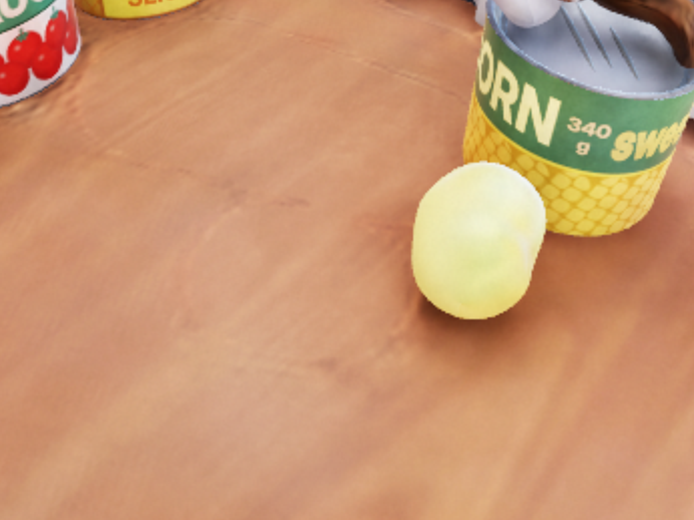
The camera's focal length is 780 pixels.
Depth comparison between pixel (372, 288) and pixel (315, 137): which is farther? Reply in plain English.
The farther one is pixel (315, 137).
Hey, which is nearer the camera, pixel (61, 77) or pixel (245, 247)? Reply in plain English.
Pixel (245, 247) sits closer.
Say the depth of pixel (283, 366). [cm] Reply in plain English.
Approximately 19.6 centimeters.
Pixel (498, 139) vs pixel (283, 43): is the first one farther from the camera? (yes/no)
No.
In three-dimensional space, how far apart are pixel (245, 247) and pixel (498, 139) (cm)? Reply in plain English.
I get 7.9 centimeters.
